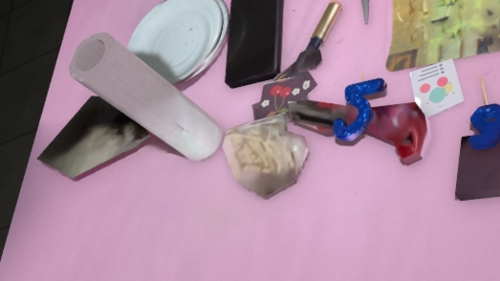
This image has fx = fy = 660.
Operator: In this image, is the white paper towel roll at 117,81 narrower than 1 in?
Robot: No
